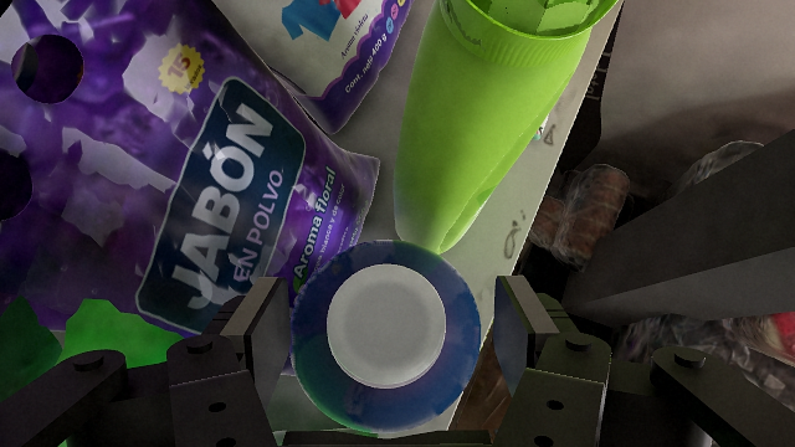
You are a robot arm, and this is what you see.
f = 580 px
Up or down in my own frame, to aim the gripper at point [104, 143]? You'd move up.
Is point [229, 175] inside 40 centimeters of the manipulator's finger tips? Yes.
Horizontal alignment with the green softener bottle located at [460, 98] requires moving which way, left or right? I'm going with right.
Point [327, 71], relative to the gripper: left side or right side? Point [327, 71]? left.
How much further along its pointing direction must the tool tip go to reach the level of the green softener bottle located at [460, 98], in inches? That'd be 2.8 inches.
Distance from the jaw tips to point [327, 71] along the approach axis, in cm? About 26.3 centimeters along the axis.
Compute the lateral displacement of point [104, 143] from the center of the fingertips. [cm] 12.8 centimeters to the left, approximately.
